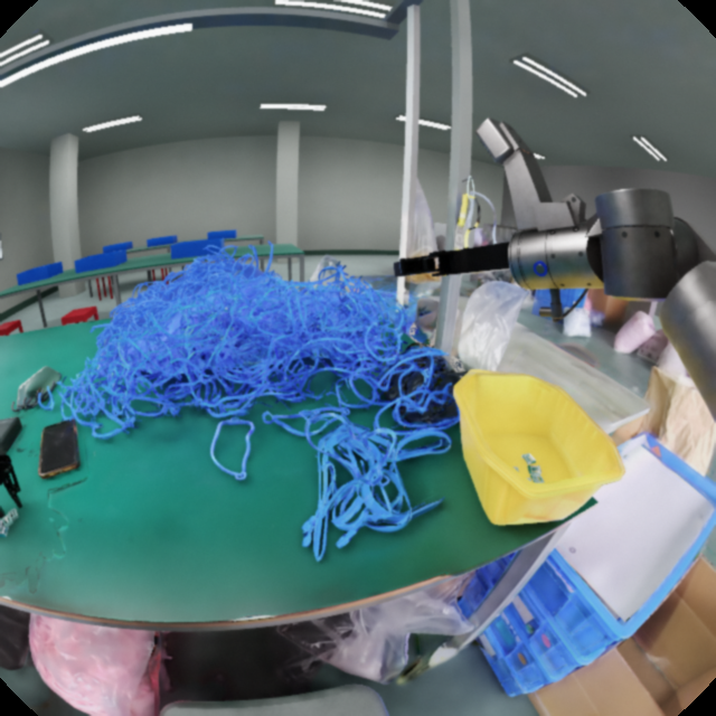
> Give me the range from the camera to point 709,273. Report lengths in cm.
11.3
> which of the black phone located at 63,441 and the plastic bag located at 501,311 does the camera see from farther away
plastic bag
> what is distance between the blue crate located at 530,658 and the yellow plastic bin located at 519,410
Report lengths in cm.
61.8
